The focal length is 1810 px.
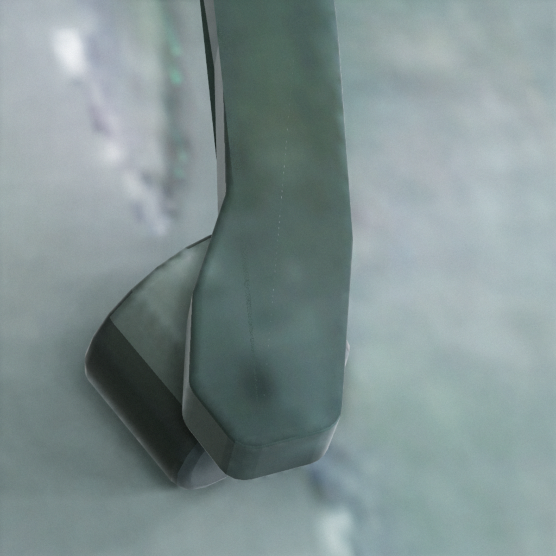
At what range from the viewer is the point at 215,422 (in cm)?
47.3

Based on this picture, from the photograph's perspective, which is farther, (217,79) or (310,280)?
(217,79)

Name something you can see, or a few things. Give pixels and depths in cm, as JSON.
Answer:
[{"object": "office chair", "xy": [189, 352], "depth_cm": 48.1}]

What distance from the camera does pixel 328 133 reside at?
51.6cm

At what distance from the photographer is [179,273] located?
20.12 inches

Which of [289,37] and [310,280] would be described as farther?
[289,37]

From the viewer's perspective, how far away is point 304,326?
1.596ft

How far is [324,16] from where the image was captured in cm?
53.5

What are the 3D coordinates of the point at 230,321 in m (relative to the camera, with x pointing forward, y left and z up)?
(0.484, 0.013, -0.012)

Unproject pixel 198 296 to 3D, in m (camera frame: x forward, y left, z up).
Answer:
(0.487, 0.021, -0.005)

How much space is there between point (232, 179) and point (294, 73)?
0.041 meters

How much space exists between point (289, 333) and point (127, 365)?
0.054 m

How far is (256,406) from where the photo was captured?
18.65 inches

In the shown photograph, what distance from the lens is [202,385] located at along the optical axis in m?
0.475

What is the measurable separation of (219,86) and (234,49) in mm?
13

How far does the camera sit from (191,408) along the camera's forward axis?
48.4 cm

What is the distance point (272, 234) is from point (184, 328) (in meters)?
0.037
